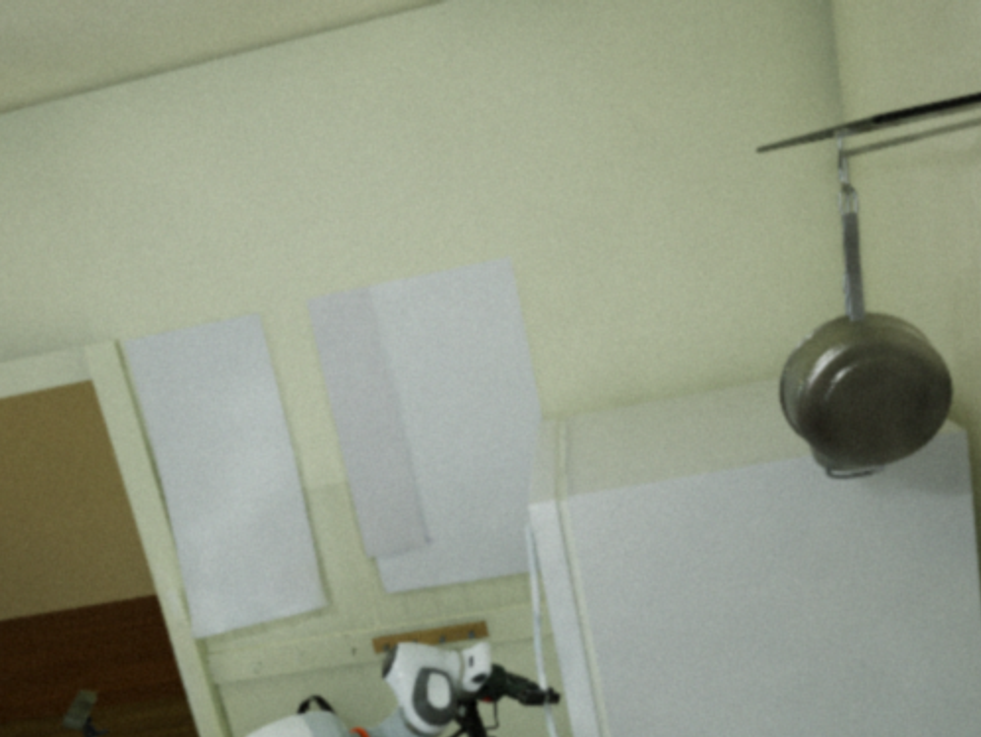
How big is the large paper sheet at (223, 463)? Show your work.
Real size ≈ 80.8 cm
Edge pixels: (193, 327), (259, 622)
Size in the image = √((259 - 193)² + (622 - 327)²) = 302 px
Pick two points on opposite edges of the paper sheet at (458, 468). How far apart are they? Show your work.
Real size ≈ 82.8 cm
Edge pixels: (451, 268), (463, 581)
Size in the image = √((463 - 451)² + (581 - 268)²) = 313 px
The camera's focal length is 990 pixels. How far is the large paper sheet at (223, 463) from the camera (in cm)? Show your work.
Distance = focal length · real size / size in the image = 990 · 80.8 / 302 = 264.9 cm
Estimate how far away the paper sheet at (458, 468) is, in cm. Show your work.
Distance = focal length · real size / size in the image = 990 · 82.8 / 313 = 261.9 cm
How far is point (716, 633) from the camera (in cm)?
185.6
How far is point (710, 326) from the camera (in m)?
2.453
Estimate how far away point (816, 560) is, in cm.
180.0
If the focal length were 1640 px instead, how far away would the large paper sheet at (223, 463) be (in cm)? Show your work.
Distance = focal length · real size / size in the image = 1640 · 80.8 / 302 = 438.8 cm
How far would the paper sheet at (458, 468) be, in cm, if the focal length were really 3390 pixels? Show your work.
Distance = focal length · real size / size in the image = 3390 · 82.8 / 313 = 896.8 cm
